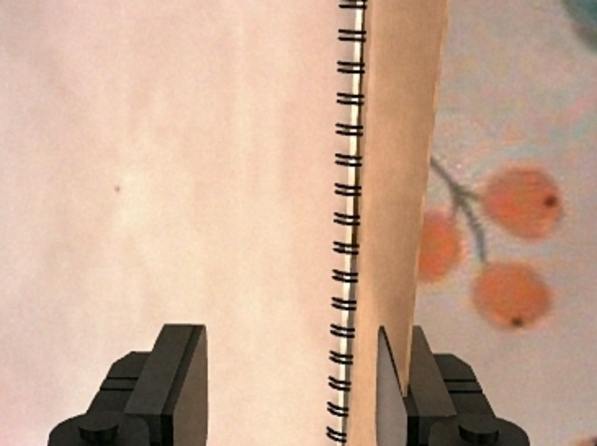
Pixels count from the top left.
Find the distance between the spot at pixel (92, 234) and the camera.
a) 134.2 cm
b) 62.5 cm
c) 29.1 cm
d) 13.5 cm
c) 29.1 cm

Is the spot at pixel (69, 190) less than 10 cm out from the lens?
a) No
b) Yes
a) No

Along the viewing direction, how far away is the spot at pixel (69, 160)?
a) 28.6 cm
b) 17.4 cm
c) 46.9 cm
d) 10.6 cm
a) 28.6 cm

Could you estimate how far the spot at pixel (5, 283) is from the camera?
a) 17.6 cm
b) 30.1 cm
b) 30.1 cm

Let me know whether the spot at pixel (391, 306) is farther from the camera than 20 cm.
a) No
b) Yes
a) No

